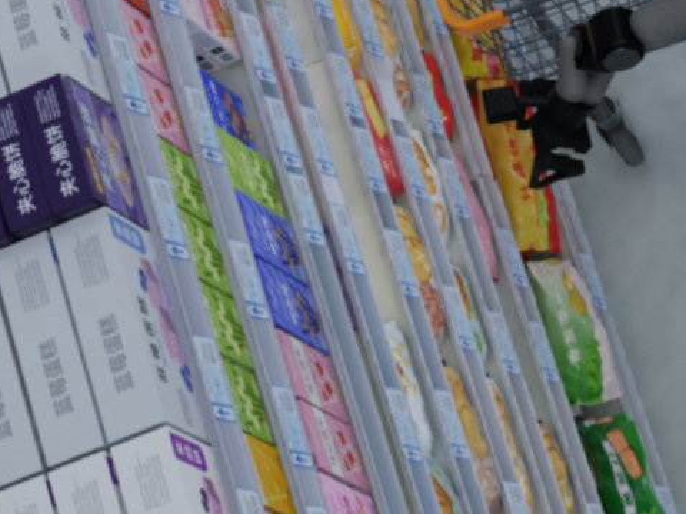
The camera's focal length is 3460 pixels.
### For this image, determine the depth of the gray wire shopping cart at x=543, y=20. Roughly is fine.
17 feet

### Hey, which is nearer the camera, pixel x=153, y=249 or pixel x=513, y=182?
pixel x=153, y=249

### In the actual world, pixel x=50, y=373 is how far from the gray wire shopping cart at x=543, y=20? Roughly is fine.
6 feet

### how about pixel x=666, y=92, is it farther than 40 feet from the camera
Return a boolean.
false

### Quick one: depth of pixel x=17, y=326? Roughly is fine.
11 feet

### How far away from the viewer does pixel x=50, y=373 sit? Roughly is fine.
11 feet

